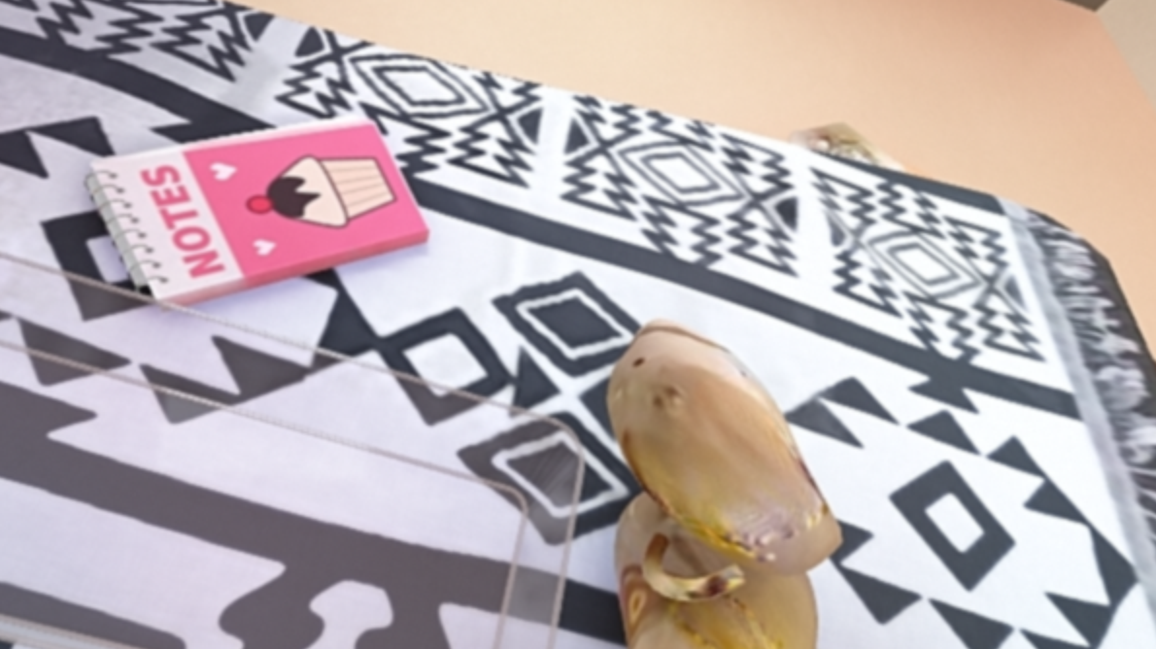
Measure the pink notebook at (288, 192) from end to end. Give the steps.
Physical size ~ 12.7 cm
Edge pixels: (113, 240), (396, 164)
Size in the image = sqrt((396 - 113)**2 + (240 - 164)**2) = 293 px
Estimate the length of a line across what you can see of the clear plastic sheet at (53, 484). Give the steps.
Physical size ~ 10.4 cm
Edge pixels: (15, 643), (102, 281)
Size in the image = sqrt((102 - 15)**2 + (643 - 281)**2) = 372 px
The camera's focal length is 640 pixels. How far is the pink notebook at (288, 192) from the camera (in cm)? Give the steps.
Distance from the camera = focal length * physical size / size in the image = 640 * 12.7 / 293 = 27.7 cm
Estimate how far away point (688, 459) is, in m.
0.18
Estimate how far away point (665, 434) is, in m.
0.19
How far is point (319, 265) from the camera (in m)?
0.29
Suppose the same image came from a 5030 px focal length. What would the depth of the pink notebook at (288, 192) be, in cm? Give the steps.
Distance from the camera = focal length * physical size / size in the image = 5030 * 12.7 / 293 = 218.0 cm
